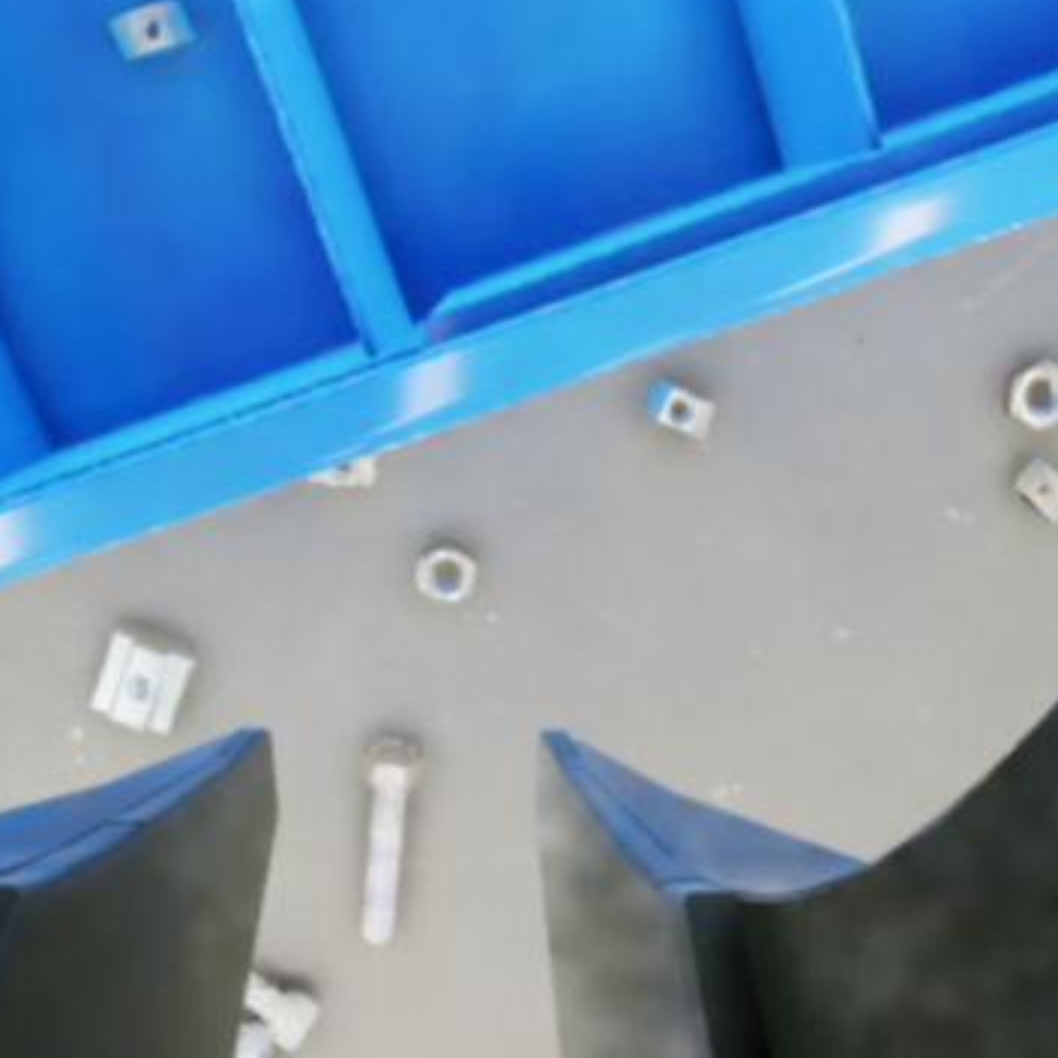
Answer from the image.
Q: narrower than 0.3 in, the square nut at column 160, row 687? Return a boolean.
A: False
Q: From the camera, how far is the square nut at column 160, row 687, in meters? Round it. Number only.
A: 0.27
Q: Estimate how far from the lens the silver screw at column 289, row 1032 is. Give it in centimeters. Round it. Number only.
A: 28
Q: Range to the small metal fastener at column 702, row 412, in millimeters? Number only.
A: 247
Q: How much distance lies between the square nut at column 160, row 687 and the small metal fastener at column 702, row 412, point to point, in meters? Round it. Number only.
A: 0.13
